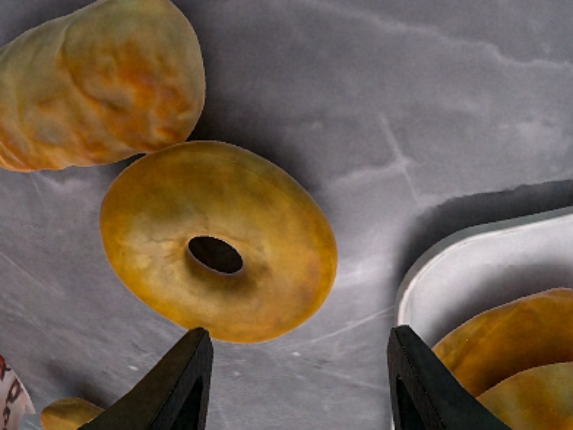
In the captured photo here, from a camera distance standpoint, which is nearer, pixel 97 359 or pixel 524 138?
pixel 524 138

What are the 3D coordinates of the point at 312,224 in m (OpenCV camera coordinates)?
(0.009, 0.003, 0.124)

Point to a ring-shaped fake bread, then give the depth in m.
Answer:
(272, 246), 0.125 m

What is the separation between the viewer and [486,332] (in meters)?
0.139

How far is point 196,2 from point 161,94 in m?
0.045

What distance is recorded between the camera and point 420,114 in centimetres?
12.7

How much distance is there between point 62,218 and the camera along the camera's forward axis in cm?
16.1

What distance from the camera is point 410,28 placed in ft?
0.372

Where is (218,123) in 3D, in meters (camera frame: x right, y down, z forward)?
(-0.027, -0.035, 0.135)

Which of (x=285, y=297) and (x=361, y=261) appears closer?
(x=285, y=297)

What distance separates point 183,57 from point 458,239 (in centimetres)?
12.1

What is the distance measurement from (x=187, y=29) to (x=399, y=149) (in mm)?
91

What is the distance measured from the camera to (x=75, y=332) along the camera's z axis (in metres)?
0.197

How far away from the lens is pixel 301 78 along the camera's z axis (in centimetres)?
12.5

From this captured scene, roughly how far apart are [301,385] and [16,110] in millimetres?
194

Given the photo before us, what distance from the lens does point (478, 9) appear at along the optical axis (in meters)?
0.107

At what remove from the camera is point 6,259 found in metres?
0.180

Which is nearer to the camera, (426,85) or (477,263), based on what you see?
(426,85)
